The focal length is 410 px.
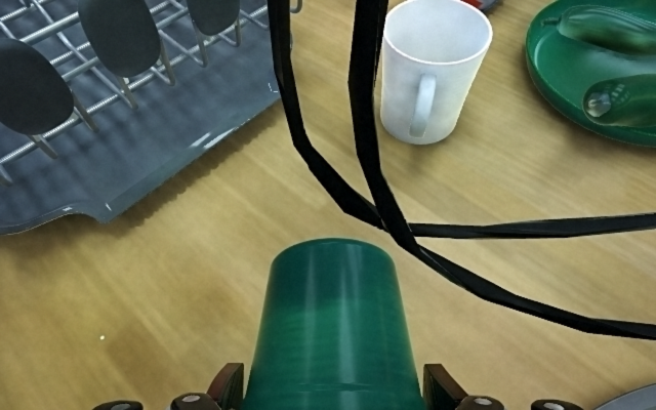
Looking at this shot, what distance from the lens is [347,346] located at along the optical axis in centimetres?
13.8

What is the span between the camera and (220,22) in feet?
0.910

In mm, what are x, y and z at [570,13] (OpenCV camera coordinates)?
(218, -172, 366)

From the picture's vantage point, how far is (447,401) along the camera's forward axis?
134 mm

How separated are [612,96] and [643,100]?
0.89 inches

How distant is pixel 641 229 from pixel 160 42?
0.266m

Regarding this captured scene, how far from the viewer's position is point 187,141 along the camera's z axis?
312mm

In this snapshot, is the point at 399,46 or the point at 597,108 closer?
the point at 597,108

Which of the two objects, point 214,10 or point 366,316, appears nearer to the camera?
point 366,316

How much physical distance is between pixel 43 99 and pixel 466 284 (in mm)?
248

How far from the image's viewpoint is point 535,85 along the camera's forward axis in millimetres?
351

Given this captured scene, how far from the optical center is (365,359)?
13.7 cm

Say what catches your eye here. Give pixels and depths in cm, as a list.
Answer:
- white mug (426, 63): 25.7 cm
- dark green vegetable (609, 101): 27.2 cm

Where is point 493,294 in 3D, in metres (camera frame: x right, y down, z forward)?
(0.028, 0.015, 0.069)

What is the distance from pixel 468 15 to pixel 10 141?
355mm

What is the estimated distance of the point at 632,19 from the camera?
0.350m

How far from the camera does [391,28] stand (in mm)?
294

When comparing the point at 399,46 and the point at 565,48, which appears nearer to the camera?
the point at 399,46
